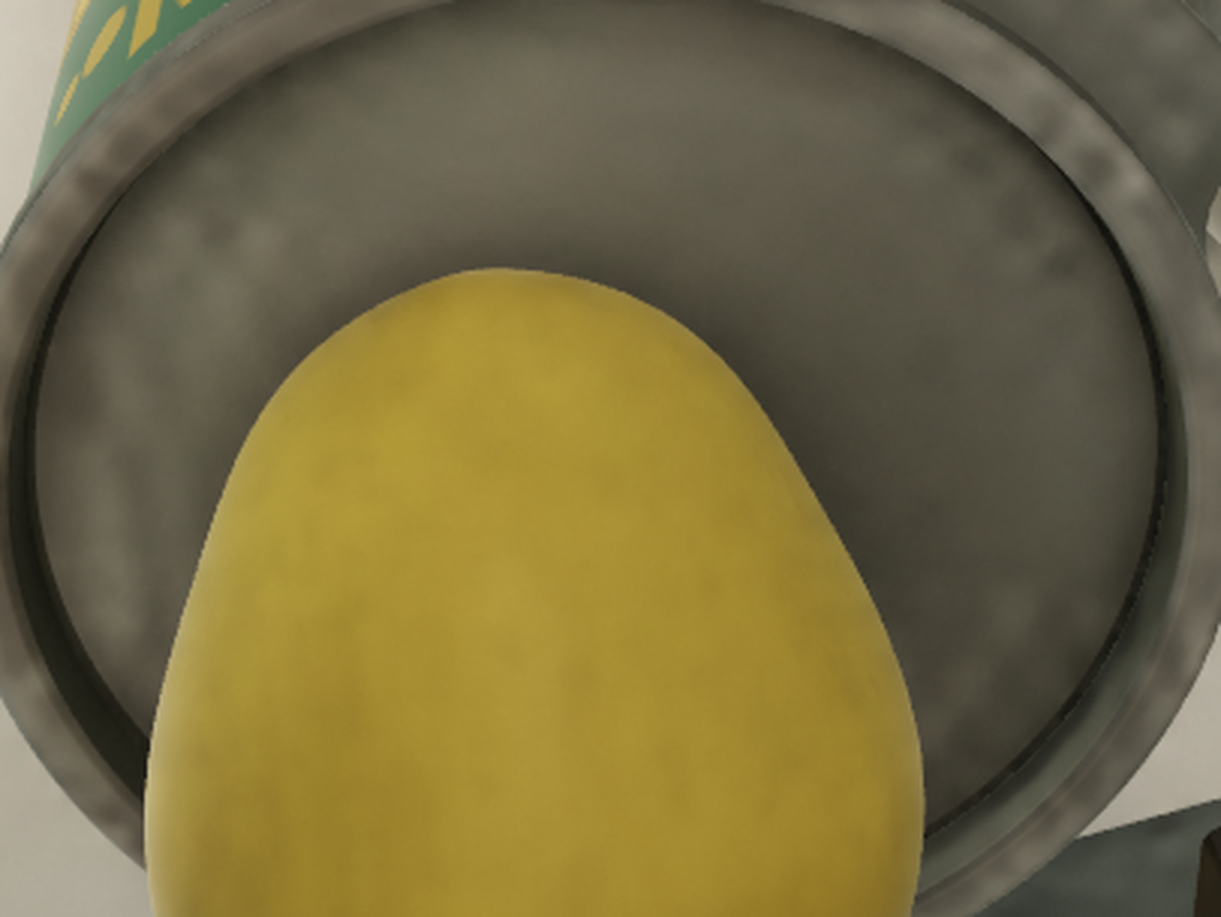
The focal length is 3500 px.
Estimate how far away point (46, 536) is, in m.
0.180
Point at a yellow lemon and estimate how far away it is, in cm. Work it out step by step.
Location: (584, 780)
Edge pixels: (174, 644), (916, 891)
Span in pixels = √((916 − 174)² + (891 − 644)²) = 782 px
True span ≈ 3.4 cm
Distance = focal length × true span ÷ span in pixels = 3500 × 3.4 ÷ 782 = 15.2 cm
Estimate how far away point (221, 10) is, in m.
0.163
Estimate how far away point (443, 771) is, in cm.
14.2
